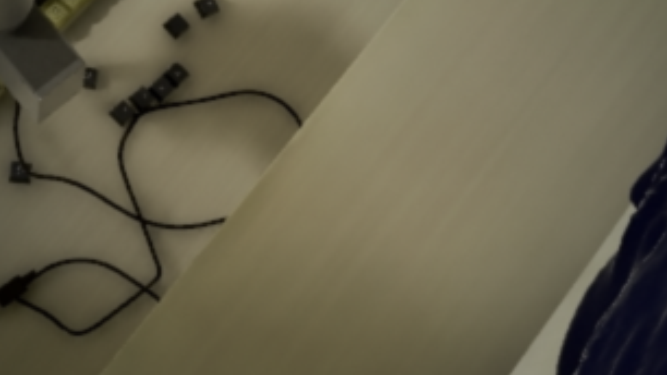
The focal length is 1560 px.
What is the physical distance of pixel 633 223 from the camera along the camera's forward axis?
0.860 metres

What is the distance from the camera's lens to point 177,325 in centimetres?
103.2

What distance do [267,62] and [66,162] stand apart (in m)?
0.193

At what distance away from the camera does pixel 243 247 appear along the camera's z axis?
1051 millimetres

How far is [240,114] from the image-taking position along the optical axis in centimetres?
132.6

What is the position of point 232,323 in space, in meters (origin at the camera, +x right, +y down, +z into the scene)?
(-0.067, 0.090, 1.039)

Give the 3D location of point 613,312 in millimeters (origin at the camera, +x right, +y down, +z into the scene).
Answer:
(140, 63, 795)

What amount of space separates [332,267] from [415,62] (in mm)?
159

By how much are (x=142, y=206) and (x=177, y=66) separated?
122mm

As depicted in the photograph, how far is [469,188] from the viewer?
3.581 ft

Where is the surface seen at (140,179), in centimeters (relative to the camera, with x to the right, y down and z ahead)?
(-16.1, -0.6, 129.8)

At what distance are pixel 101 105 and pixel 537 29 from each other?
1.271ft

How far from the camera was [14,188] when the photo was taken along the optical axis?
1275 mm

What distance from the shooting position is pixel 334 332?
1.052 meters

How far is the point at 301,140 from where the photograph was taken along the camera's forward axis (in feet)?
3.527

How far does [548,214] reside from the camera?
109.9 cm
